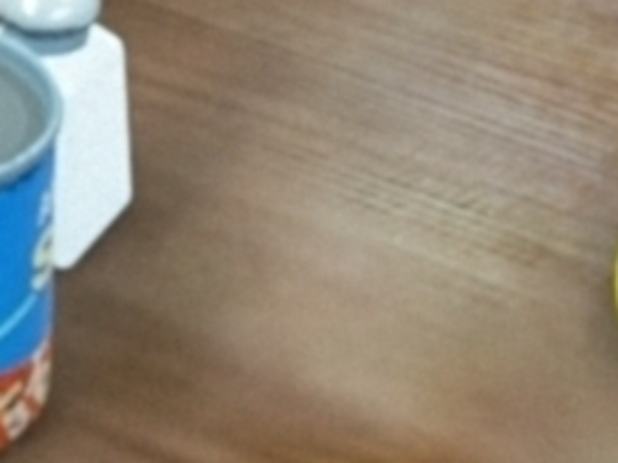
Input: What depth would a depth sensor at the camera report for the point at (559, 382)? A rough figure will do. Use a full sentence.
Output: Seen from the camera, the point at (559, 382) lies at a depth of 58 cm.
Input: Which is nearer to us in this shot, the point at (445, 26) or the point at (473, 450)? Use a full sentence.
Output: From the camera's viewpoint, the closer of the point at (445, 26) and the point at (473, 450) is the point at (473, 450).
Input: the depth at the point at (67, 96)? A rough figure will do. Use a full sentence.
Output: The range from the camera to the point at (67, 96) is 57 cm.
Input: Taking depth into account, what's the distance between the point at (445, 26) and the point at (206, 96)? A rough figure will do. Use a full sentence.
Output: distance from the point at (445, 26) to the point at (206, 96) is roughly 9 cm
Input: What's the distance to the point at (206, 96) from the camera position? A rough figure will do. Use a full sentence.
Output: Along the camera's viewing axis, the point at (206, 96) is 67 cm out.
Input: Need depth of the point at (345, 65) from the camera. A rough figure will do. Use a full sentence.
Output: The distance from the camera to the point at (345, 65) is 69 cm.
Input: Is it more than 50 cm from the camera to the point at (334, 306)? Reply YES or NO.
Output: YES
Input: How far does the point at (345, 65) sit from the point at (473, 450)? A rough figure will do. Reply in plain English.
Output: Straight-line distance, the point at (473, 450) to the point at (345, 65): 17 cm.
